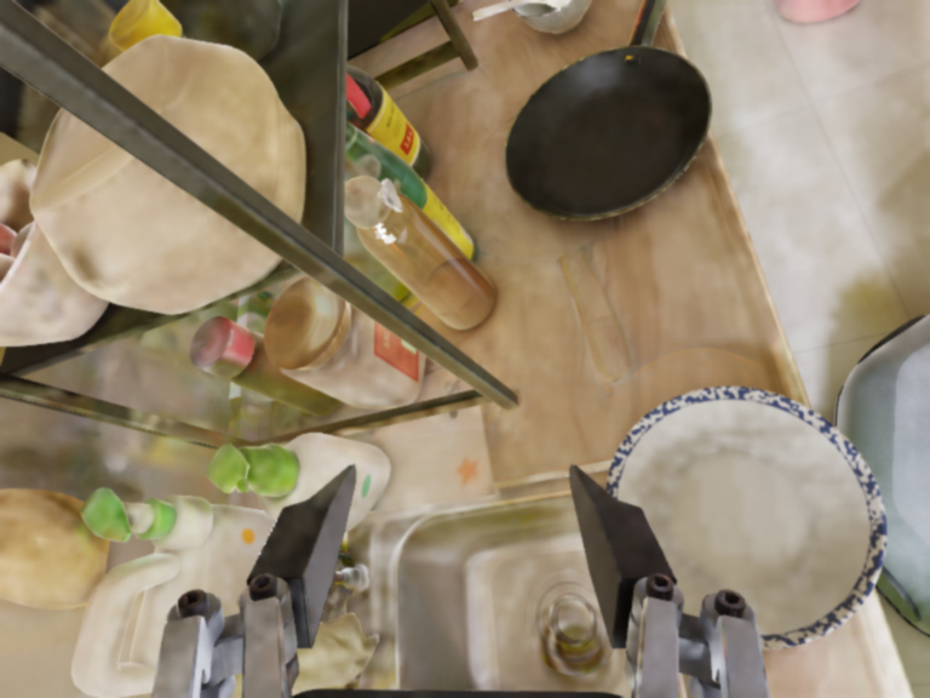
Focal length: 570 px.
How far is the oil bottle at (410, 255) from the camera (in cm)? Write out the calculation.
True span ≈ 6.1 cm
Opposite edges: (392, 273), (438, 228)
Span in pixels = √((438 - 392)² + (273 - 228)²) = 64 px
Distance = focal length · true span / span in pixels = 570 · 6.1 / 64 = 54.3 cm
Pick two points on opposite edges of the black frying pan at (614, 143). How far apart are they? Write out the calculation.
True span ≈ 21.9 cm
Opposite edges: (523, 202), (692, 63)
Span in pixels = √((692 - 523)² + (202 - 63)²) = 219 px
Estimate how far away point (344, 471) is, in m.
0.174
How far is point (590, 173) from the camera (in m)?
0.636
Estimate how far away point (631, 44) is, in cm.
63.3
